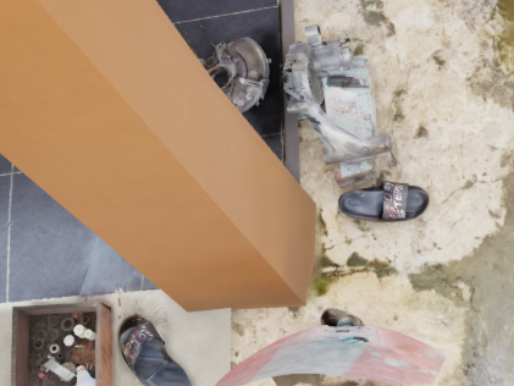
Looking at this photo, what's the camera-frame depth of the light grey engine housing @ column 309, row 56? 4.0 meters.
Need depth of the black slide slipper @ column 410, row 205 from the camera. 3.9 meters.
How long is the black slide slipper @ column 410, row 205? 0.3 meters.
